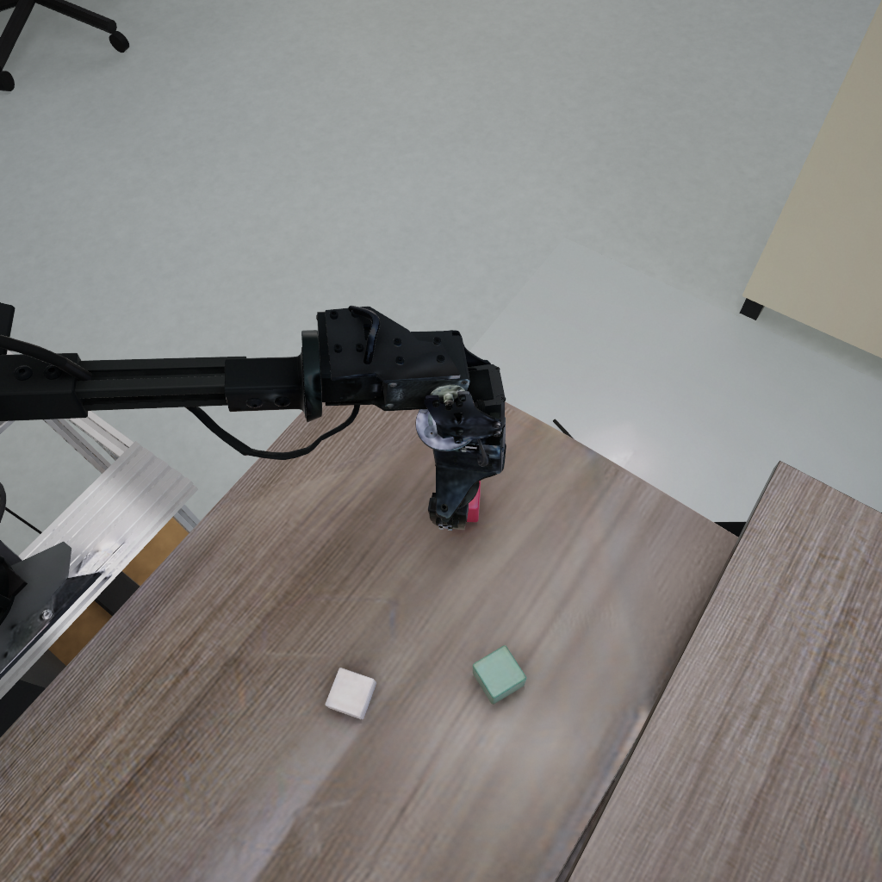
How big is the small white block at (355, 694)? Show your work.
Actual span ≈ 3.1 cm
Edges: (331, 686), (370, 700)
Span in pixels = √((370 − 331)² + (700 − 686)²) = 41 px
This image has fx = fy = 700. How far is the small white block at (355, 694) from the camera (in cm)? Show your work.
Distance = focal length × actual span / span in pixels = 700 × 3.1 / 41 = 52.9 cm
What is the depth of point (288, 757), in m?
0.537
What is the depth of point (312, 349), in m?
0.374
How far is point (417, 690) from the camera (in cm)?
55.5
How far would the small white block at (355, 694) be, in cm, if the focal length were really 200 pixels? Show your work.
Distance = focal length × actual span / span in pixels = 200 × 3.1 / 41 = 15.1 cm
